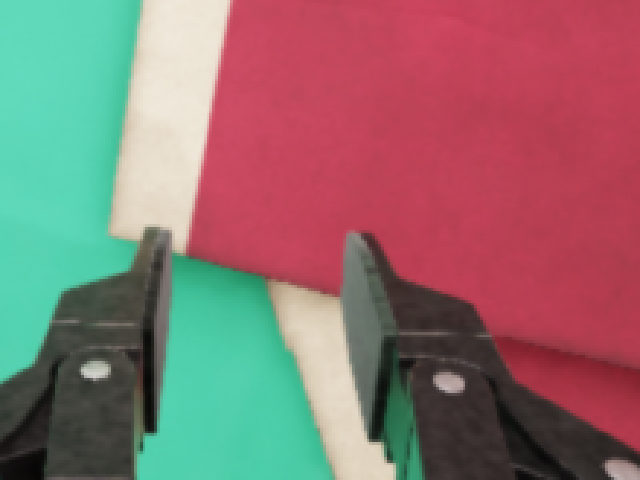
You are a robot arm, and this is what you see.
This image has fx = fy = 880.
measured depth of the spot at pixel (x=129, y=359):
12.1 cm
distance from camera to the spot at pixel (x=112, y=301):
13.5 cm
nearer the camera, the spot at pixel (x=481, y=423) or the spot at pixel (x=475, y=7):
The spot at pixel (x=481, y=423)
measured depth of the spot at pixel (x=443, y=213):
22.6 cm
range to the spot at pixel (x=373, y=80):
21.9 cm
the spot at pixel (x=373, y=80) / the spot at pixel (x=129, y=359) distance:
12.0 cm
viewer distance to the spot at pixel (x=589, y=225):
22.3 cm
